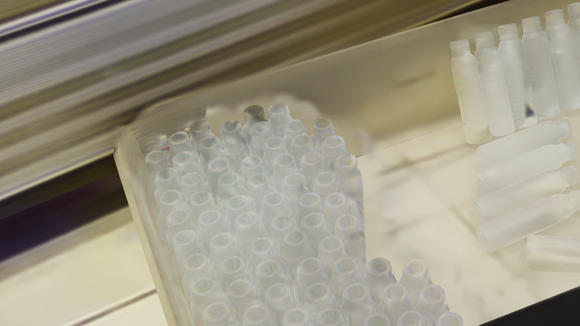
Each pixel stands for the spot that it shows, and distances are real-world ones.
dist pixel 554,213 to pixel 570,261 - 3.2 cm
pixel 455,155 or pixel 570,261 in front - Pixel 570,261
closer to camera (pixel 558,149 vs pixel 398,325) - Pixel 398,325
pixel 522,275 depth (from camera) - 46.0 cm
pixel 455,26 depth value - 51.8 cm
estimated depth of pixel 554,213 - 47.2 cm
